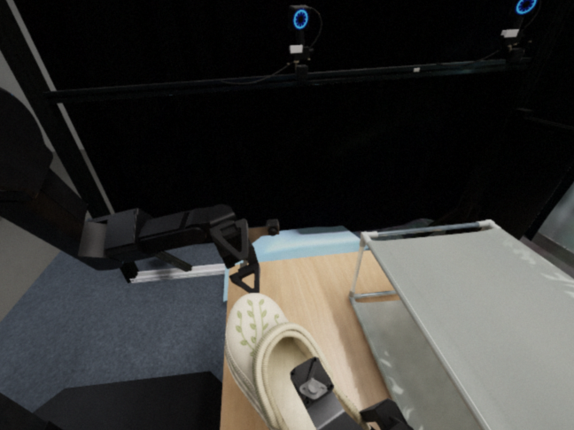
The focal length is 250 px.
In this image, the depth of point (506, 324) is roughly 35cm.
From where the picture was taken, point (534, 204) is about 124cm away.
Relative to the camera, point (200, 127) sits at a depth of 139cm.
The distance from point (569, 44) to point (506, 324) is 147cm.
Relative to the camera, point (200, 192) sits at a depth of 156cm.
